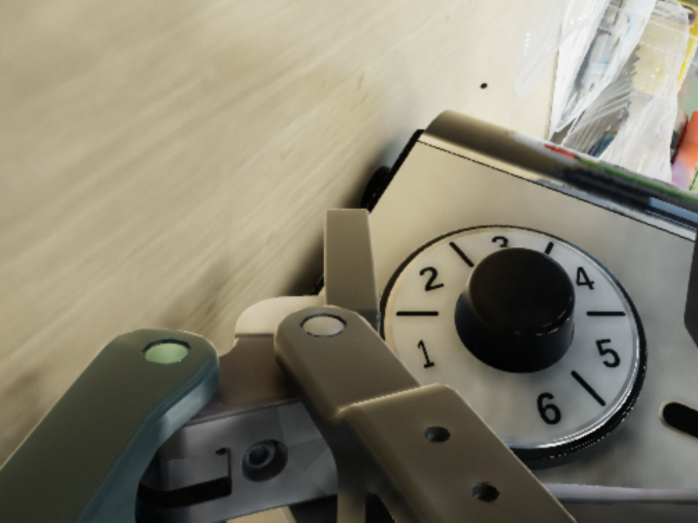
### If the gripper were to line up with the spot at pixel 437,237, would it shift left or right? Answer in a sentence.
For alignment with the spot at pixel 437,237, the direction of travel is left.

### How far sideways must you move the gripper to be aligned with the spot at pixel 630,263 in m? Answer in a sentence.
Taken left-right from the claw, the spot at pixel 630,263 is located 0.028 m right.

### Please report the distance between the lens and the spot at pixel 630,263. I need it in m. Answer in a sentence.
The distance from the camera to the spot at pixel 630,263 is 0.204 m.

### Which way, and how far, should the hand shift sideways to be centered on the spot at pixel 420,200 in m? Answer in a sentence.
The arm's lateral step to align the jaws with the spot at pixel 420,200 is 0.015 m left.

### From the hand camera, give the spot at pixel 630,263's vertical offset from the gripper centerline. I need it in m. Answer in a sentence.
According to the wrist camera, the spot at pixel 630,263 sits relative to the claw's center line at 0.017 m down.

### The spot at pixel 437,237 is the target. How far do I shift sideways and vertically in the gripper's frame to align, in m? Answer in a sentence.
The alignment correction needed for the spot at pixel 437,237 in the gripper's own frame is 0.012 m left and 0.010 m down.

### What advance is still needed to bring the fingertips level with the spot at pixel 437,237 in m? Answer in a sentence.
The axial distance from the jaws to the spot at pixel 437,237 is 0.030 m.

